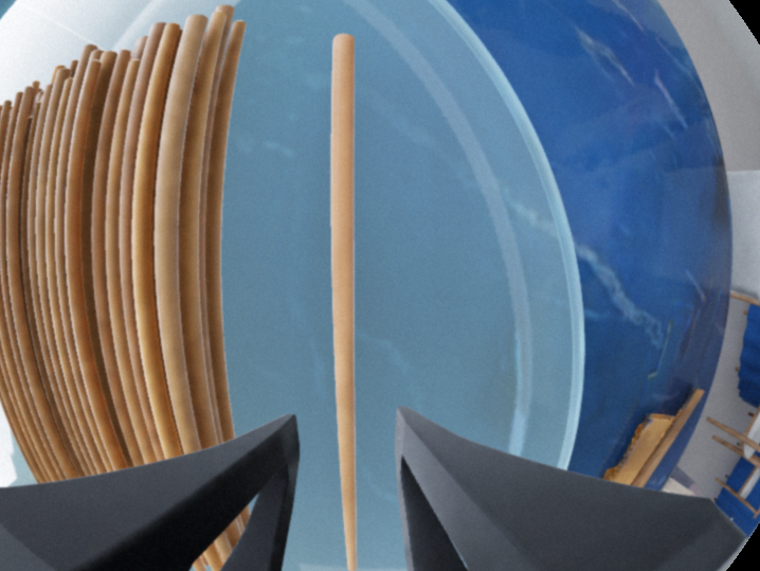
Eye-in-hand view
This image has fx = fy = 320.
Q1. side-to-side offset of pixel (58, 402) from fingertips
(in cm)
A1. 14 cm left.

Q2. whats the distance gripper tips -> the chopstick at pixel (339, 167)
(in cm)
A2. 8 cm.

Q3. remaining fingertip advance to pixel (48, 246) in cm?
A3. 1 cm.

